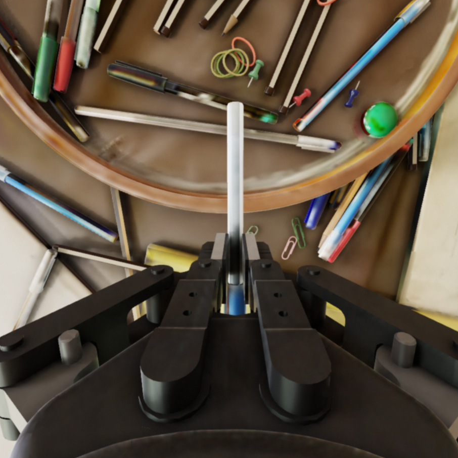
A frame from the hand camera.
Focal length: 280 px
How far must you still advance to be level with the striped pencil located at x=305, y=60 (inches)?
The striped pencil located at x=305, y=60 is 4.4 in ahead.

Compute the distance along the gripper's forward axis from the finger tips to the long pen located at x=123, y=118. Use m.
0.105 m ahead.

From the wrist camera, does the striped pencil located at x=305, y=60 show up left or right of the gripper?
Right.

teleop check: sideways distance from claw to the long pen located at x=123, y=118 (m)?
Approximately 0.095 m left.

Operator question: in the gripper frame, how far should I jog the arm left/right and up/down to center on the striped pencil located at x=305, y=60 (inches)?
Move the gripper 2.3 in right and 4.8 in up.

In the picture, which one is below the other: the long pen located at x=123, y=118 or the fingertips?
The fingertips appear below the long pen located at x=123, y=118 in the picture.

